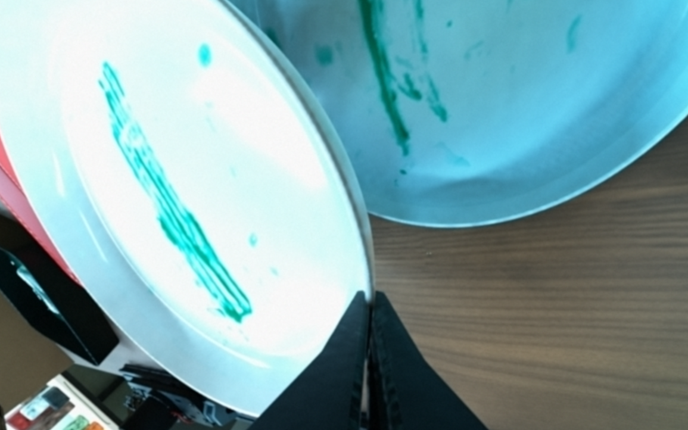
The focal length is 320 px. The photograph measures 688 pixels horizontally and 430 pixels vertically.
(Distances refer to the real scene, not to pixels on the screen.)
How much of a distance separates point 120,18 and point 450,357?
0.882 ft

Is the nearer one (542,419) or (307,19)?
(307,19)

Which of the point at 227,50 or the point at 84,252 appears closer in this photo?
the point at 227,50

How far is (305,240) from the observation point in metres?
0.11

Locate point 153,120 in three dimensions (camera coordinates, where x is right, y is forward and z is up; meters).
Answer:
(-0.073, 0.123, 0.037)

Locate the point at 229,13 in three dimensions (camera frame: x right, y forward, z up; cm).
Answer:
(-2.4, 6.5, 4.2)

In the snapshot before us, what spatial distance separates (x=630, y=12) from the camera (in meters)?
0.10

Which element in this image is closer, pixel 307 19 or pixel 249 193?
pixel 249 193

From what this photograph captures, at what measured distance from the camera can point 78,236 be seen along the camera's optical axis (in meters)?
0.18

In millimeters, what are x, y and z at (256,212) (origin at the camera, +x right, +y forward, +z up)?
(-32, 118, 1)

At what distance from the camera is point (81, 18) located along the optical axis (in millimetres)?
115

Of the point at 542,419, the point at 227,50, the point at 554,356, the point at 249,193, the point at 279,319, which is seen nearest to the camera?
the point at 227,50

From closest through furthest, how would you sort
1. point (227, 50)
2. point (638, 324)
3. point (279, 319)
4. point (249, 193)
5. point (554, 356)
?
point (227, 50) < point (249, 193) < point (279, 319) < point (638, 324) < point (554, 356)

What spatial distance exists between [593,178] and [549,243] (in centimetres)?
5.6

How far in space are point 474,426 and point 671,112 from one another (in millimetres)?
118

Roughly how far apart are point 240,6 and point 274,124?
9.0cm

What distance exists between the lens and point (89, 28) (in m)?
0.12

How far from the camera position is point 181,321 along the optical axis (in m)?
0.18

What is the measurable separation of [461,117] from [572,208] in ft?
0.23

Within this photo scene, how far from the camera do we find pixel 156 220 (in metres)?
0.15

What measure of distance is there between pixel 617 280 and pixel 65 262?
57.8 centimetres

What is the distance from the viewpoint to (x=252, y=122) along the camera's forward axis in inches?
3.95

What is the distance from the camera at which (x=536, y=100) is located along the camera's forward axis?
123 millimetres
